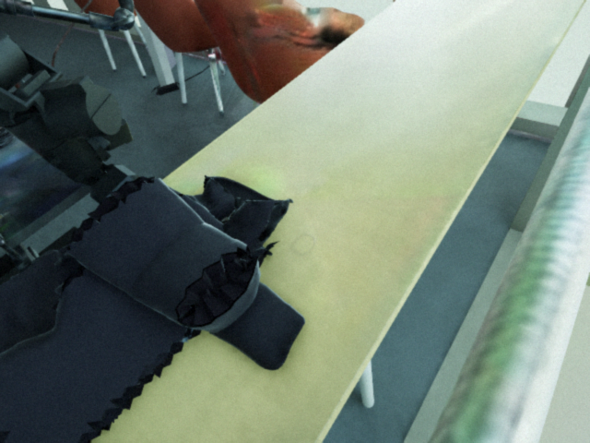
Input: What's the depth to the black garment at pixel x=176, y=254? Roughly is fine. Tell me briefly.
Output: 35 centimetres, roughly.
Input: Give me the direct distance from pixel x=28, y=315 to the black garment at pixel x=176, y=254. Roughly is fine. Tell me briefly.
Output: Around 24 centimetres.
Input: depth of pixel x=192, y=30
Roughly is fine. Tell me briefly.
Output: Looks like 170 centimetres.
